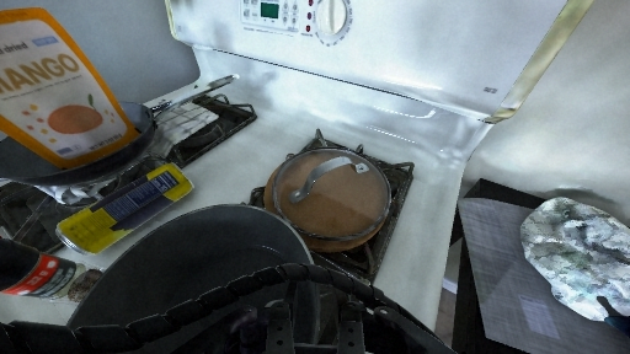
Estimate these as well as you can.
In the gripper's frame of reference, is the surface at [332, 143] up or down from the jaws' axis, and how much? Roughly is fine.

0.20 m up.

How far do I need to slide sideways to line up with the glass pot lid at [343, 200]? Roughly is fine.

0.04 m right.

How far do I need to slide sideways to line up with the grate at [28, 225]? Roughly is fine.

0.38 m left.

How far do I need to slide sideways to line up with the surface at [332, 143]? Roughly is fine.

0.04 m right.

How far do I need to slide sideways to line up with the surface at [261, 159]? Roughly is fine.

0.11 m left.

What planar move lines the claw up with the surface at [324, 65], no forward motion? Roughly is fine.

0.02 m right, 0.32 m up.

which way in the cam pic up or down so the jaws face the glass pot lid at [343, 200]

Up.

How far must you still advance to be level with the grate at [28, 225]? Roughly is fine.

Roughly 0.10 m.

